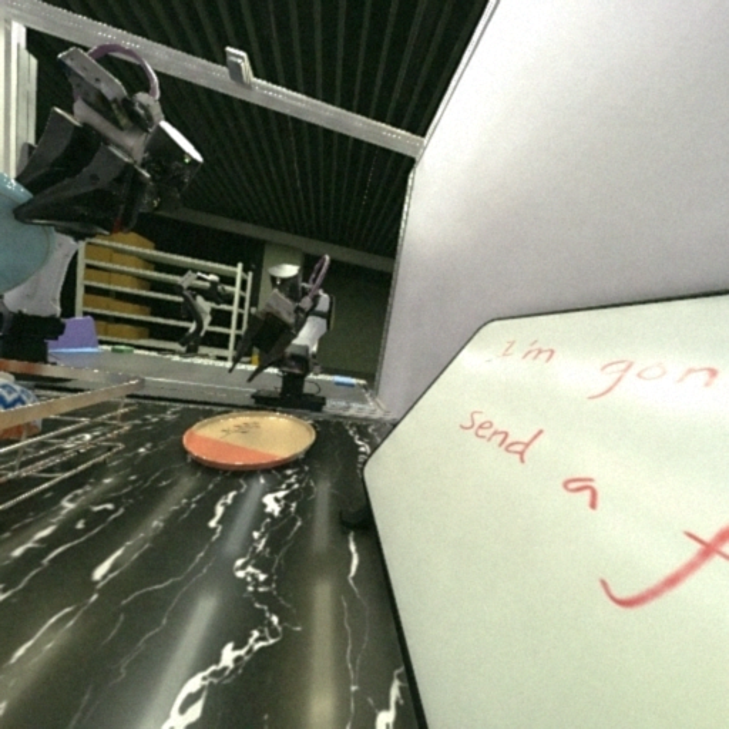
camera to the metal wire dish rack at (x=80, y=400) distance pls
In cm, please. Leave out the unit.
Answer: 20.8
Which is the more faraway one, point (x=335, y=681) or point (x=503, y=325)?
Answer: point (x=503, y=325)
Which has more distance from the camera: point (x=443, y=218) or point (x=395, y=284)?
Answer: point (x=395, y=284)
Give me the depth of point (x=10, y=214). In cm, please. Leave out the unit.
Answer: 21.9
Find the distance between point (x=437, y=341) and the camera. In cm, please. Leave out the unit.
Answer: 49.6
